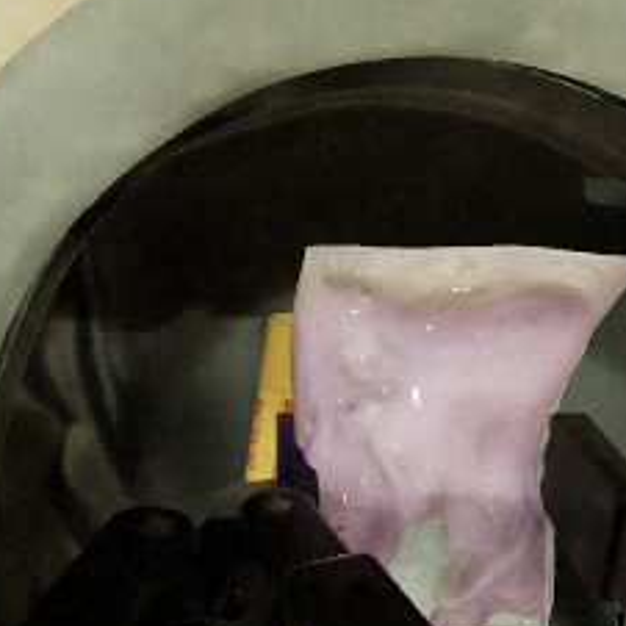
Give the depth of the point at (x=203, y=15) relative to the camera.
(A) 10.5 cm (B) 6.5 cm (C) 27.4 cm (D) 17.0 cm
A
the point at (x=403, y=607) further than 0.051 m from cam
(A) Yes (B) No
A
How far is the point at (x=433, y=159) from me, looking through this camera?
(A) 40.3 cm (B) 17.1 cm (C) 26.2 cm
B
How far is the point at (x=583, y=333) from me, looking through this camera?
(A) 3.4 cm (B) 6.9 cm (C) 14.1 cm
C
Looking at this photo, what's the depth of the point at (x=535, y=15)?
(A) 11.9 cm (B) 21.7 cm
A
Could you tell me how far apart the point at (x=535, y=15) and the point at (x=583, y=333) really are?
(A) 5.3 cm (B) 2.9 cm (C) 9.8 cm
A
